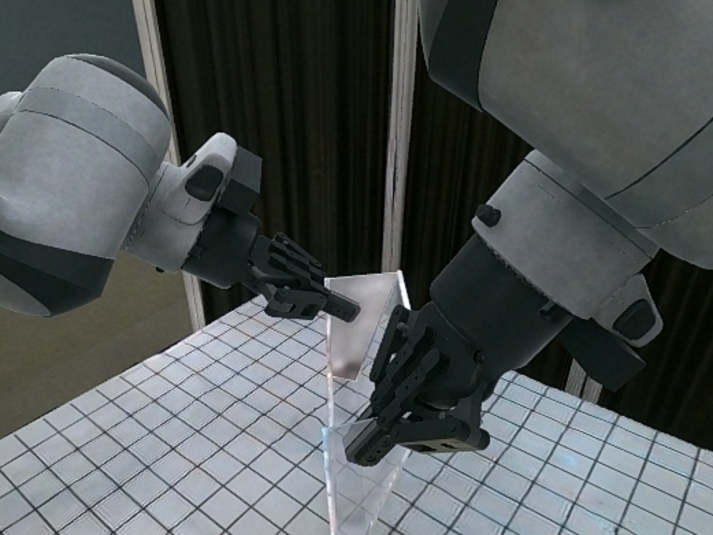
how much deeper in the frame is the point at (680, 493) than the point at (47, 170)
about 307 millimetres
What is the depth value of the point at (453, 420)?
about 304 millimetres
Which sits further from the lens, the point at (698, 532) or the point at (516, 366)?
the point at (698, 532)
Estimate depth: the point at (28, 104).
about 342 millimetres
